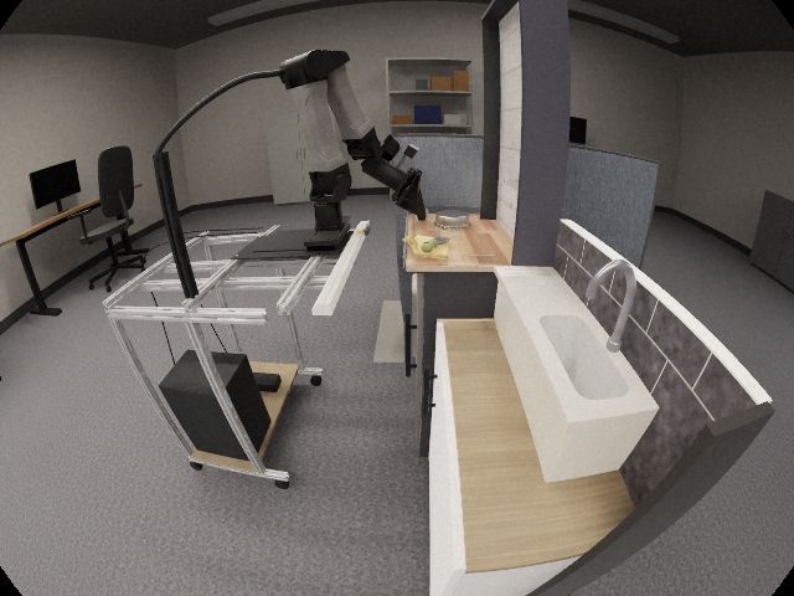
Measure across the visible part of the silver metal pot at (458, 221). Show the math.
Physical span: about 8.3 cm
Edge pixels: (435, 219), (468, 219)
Span in pixels = 468 - 435 = 33 px
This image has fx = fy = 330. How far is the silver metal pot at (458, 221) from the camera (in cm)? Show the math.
Depth = focal length * physical span / span in pixels = 330 * 8.3 / 33 = 83.0 cm
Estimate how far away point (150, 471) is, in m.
0.760
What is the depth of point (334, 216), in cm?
70.2
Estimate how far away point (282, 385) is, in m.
1.045
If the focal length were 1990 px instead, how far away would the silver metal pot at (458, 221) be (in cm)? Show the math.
Depth = focal length * physical span / span in pixels = 1990 * 8.3 / 33 = 500.5 cm
